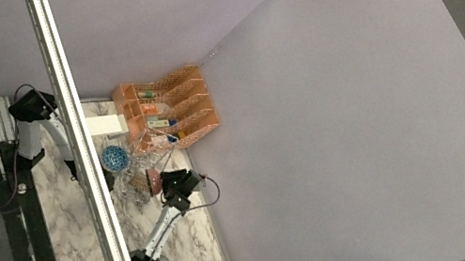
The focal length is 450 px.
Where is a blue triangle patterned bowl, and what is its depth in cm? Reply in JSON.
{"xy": [116, 162], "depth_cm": 194.7}
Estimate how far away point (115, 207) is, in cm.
186.6
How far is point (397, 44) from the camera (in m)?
1.541
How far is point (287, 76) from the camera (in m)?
1.866
